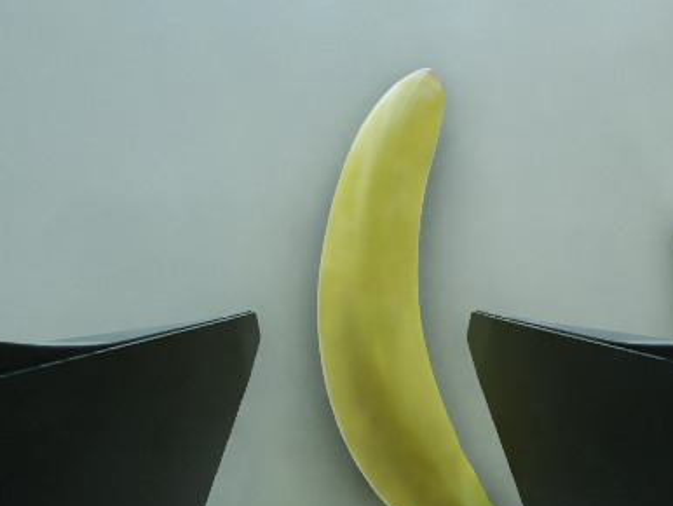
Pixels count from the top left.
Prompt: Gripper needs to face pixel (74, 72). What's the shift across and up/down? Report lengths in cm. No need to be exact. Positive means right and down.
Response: (-15, -5)

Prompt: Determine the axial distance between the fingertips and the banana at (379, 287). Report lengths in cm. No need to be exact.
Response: 1

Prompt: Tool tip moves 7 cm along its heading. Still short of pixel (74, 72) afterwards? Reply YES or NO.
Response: YES

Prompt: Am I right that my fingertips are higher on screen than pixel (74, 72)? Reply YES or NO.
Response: NO

